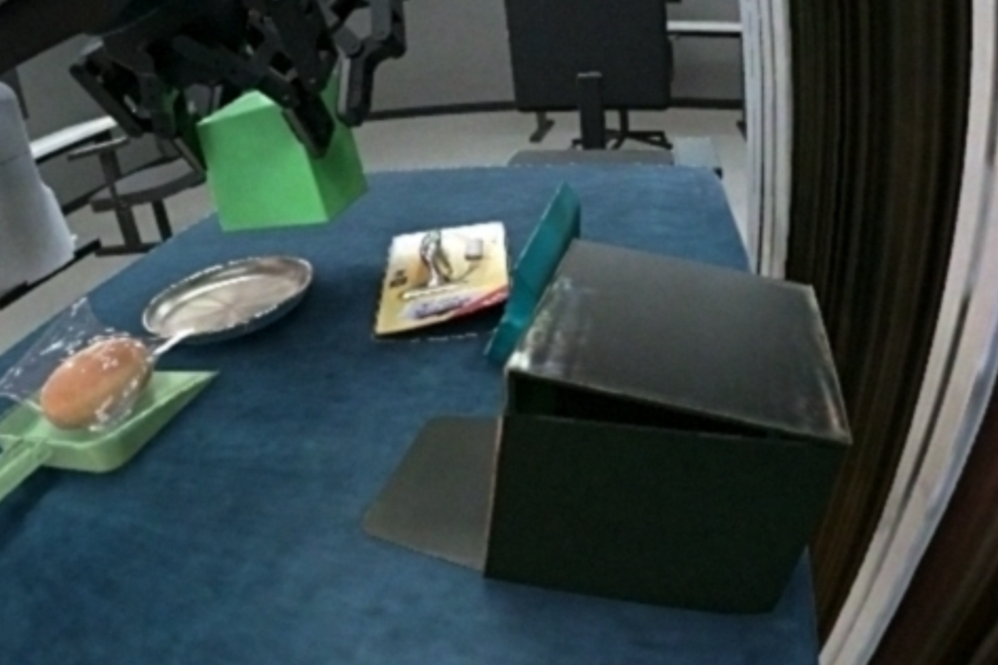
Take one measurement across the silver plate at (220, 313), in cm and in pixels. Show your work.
Real span ≈ 13.6 cm
Opposite edges: (143, 329), (314, 272)
Span in the image = √((314 - 143)² + (329 - 272)²) = 180 px
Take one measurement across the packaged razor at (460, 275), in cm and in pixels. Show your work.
Real span ≈ 9.2 cm
Opposite edges: (382, 286), (506, 269)
Span in the image = √((506 - 382)² + (286 - 269)²) = 125 px
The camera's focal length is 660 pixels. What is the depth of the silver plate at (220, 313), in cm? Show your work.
Distance = focal length · real span / span in the image = 660 · 13.6 / 180 = 49.9 cm
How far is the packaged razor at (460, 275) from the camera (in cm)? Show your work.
Distance = focal length · real span / span in the image = 660 · 9.2 / 125 = 48.6 cm
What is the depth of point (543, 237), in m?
0.39
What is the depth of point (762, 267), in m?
0.71
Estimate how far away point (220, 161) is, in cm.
34.3
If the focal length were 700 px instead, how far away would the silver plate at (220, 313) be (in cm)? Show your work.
Distance = focal length · real span / span in the image = 700 · 13.6 / 180 = 52.9 cm
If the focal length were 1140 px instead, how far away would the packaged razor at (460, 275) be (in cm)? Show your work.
Distance = focal length · real span / span in the image = 1140 · 9.2 / 125 = 83.9 cm
